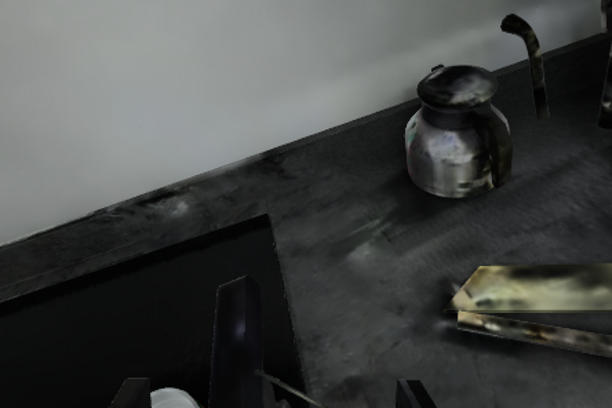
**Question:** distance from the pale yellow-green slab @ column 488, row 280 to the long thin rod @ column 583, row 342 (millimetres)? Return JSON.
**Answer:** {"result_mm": 119}

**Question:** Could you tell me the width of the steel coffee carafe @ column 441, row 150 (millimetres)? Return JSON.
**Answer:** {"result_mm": 169}

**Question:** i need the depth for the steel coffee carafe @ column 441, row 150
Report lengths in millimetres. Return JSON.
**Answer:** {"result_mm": 623}

